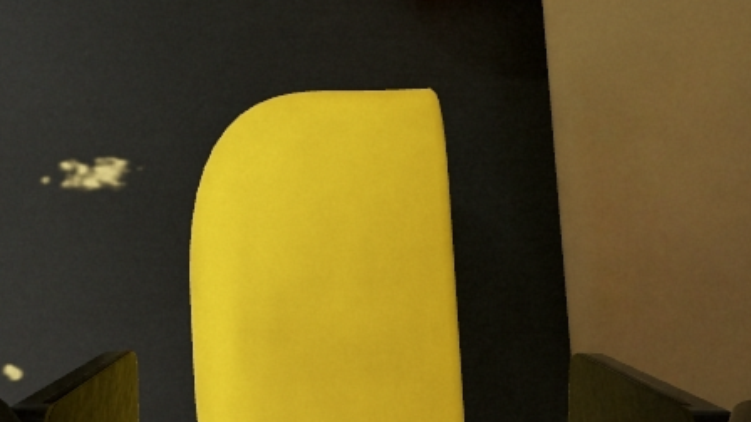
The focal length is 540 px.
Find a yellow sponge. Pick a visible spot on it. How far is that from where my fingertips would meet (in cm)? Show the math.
Where the fingertips would meet: pixel (351, 384), depth ~ 12.2 cm
Yellow sponge: pixel (326, 384), depth ~ 15.1 cm
Forward = object depth - fingertip depth = 15.1 - 12.2 = 2.9 cm
Right of the fingertips ~ -0.6 cm
Down from the fingertips ~ 0.6 cm
Straight-line distance = sqrt(forward**2 + right**2 + down**2) = sqrt(2.9**2 + (-0.6)**2 + 0.6**2) = 3.0 cm
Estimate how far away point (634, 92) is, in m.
0.194
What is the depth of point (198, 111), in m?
0.231
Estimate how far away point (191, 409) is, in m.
0.226
